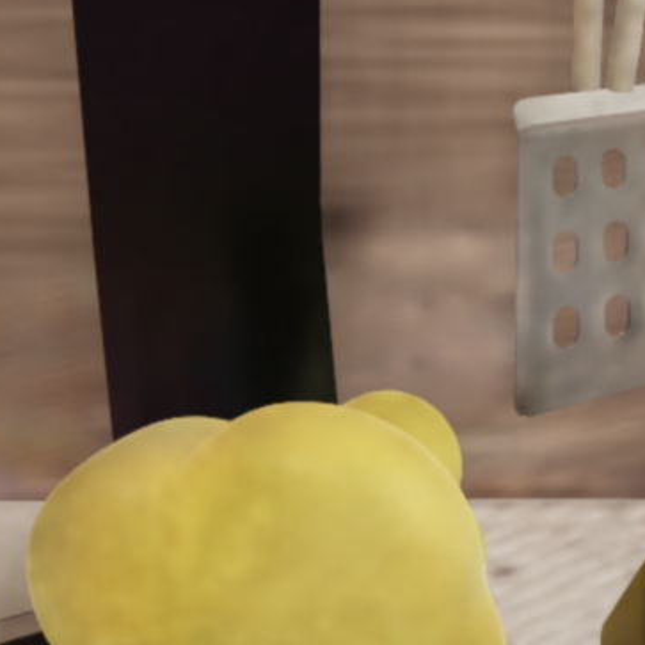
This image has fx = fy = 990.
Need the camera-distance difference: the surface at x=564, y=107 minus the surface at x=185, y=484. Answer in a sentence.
Along the viewing axis, the surface at x=564, y=107 lies beyond the surface at x=185, y=484 by 3.3 cm.
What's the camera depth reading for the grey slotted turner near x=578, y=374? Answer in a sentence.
The z-distance from the camera to the grey slotted turner near x=578, y=374 is 13.1 cm.
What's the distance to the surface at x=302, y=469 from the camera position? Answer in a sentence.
The surface at x=302, y=469 sits 9.0 cm from the camera.
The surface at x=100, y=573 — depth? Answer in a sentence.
From the viewpoint of this photo, the surface at x=100, y=573 is 9.6 cm away.
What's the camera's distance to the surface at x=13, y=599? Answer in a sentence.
Relative to the camera, the surface at x=13, y=599 sits at a depth of 18.2 cm.
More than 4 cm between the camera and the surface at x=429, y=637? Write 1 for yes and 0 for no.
1
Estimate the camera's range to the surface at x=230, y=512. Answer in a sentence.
The depth of the surface at x=230, y=512 is 9.1 cm.
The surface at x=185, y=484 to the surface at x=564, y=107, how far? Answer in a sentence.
The vector from the surface at x=185, y=484 to the surface at x=564, y=107 has a length of 7.1 cm.
